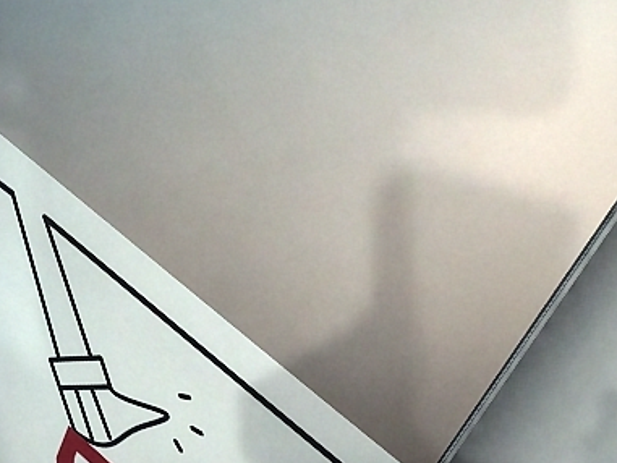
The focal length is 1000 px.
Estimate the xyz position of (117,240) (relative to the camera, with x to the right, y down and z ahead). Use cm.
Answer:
(-2.8, 0.1, 15.1)

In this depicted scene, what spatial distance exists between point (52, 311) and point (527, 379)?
76mm

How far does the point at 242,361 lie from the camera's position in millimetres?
145

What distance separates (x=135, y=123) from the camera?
0.143 m

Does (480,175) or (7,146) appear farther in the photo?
(7,146)

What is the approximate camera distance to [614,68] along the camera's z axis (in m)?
0.105

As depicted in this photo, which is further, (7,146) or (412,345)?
(7,146)

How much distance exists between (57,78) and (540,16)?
0.242 feet

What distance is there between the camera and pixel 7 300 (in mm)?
169

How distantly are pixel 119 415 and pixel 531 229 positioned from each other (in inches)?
3.12

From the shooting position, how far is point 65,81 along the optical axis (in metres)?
0.148

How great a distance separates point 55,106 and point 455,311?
2.67 inches

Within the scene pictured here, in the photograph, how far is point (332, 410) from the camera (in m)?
0.138

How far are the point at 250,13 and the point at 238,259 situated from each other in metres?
0.034

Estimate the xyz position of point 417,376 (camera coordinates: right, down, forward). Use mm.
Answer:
(14, 19, 129)

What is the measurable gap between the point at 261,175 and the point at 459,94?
1.22 inches

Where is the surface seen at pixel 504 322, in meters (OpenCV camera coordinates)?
(0.024, 0.011, 0.120)

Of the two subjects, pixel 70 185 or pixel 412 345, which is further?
pixel 70 185

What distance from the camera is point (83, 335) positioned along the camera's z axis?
0.162m

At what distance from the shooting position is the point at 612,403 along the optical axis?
0.139 metres

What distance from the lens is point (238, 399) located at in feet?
0.483
